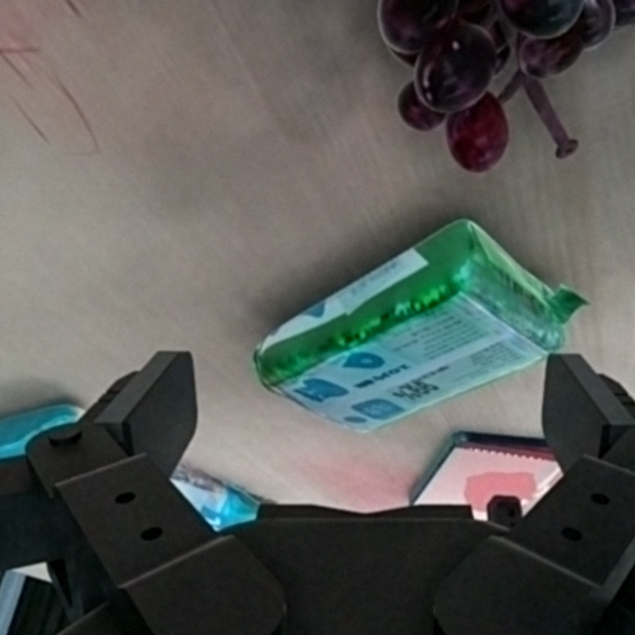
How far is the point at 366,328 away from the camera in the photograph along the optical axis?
9.11 inches

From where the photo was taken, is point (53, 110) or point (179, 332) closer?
point (53, 110)

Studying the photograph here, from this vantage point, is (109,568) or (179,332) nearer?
(109,568)

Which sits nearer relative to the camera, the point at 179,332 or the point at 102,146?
the point at 102,146

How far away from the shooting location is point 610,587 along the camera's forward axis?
65mm

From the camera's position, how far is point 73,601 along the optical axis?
0.10m

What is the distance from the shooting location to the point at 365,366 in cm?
24.6

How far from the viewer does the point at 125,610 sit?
2.61 inches

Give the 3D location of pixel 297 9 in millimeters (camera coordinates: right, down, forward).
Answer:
(-5, -84, 165)

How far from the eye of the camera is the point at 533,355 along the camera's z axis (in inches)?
9.08

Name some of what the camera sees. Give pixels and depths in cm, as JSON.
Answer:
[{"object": "green wipes pack", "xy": [459, 296], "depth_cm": 20.6}]

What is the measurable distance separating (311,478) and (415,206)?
0.29 meters

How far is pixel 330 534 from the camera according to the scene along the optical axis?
0.08 meters

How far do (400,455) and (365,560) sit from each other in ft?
1.14

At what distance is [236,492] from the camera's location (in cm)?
47.2

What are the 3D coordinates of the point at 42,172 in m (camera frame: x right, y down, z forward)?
(-0.095, -0.051, 0.224)

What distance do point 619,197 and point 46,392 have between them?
1.040 feet

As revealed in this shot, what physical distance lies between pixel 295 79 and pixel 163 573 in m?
0.15
